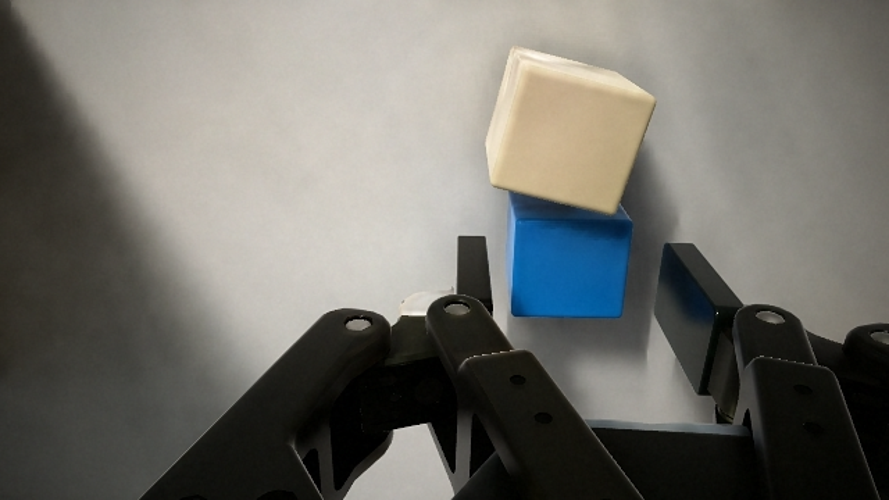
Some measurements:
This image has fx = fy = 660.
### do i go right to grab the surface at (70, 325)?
No.

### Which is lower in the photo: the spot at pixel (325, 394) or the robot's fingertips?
The spot at pixel (325, 394).

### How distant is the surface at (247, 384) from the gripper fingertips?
Roughly 11.6 cm.

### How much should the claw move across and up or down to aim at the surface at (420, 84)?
4.0 cm to the left, 4.4 cm up.

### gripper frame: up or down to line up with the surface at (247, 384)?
Down.

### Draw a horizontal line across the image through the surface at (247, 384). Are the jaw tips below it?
No.

